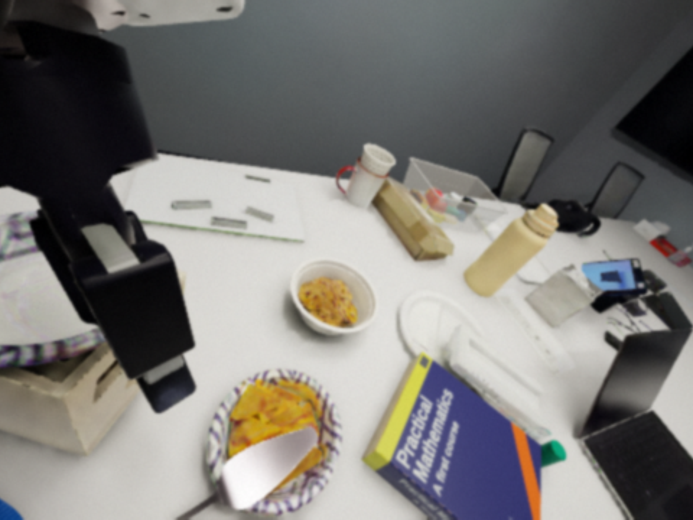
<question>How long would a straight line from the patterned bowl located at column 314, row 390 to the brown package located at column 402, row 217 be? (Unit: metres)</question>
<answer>0.489</answer>
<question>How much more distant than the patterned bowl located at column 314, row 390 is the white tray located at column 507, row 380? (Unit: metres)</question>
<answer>0.150</answer>
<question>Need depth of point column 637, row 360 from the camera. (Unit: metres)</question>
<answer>0.558</answer>
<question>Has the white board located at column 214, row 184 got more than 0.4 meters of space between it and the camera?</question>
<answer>yes</answer>
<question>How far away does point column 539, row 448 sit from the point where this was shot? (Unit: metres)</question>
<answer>0.466</answer>
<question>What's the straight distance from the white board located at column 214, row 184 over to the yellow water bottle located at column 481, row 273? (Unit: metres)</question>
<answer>0.642</answer>
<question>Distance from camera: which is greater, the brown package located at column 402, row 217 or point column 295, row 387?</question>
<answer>brown package located at column 402, row 217</answer>
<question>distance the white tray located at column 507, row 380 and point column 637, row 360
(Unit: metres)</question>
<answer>0.265</answer>
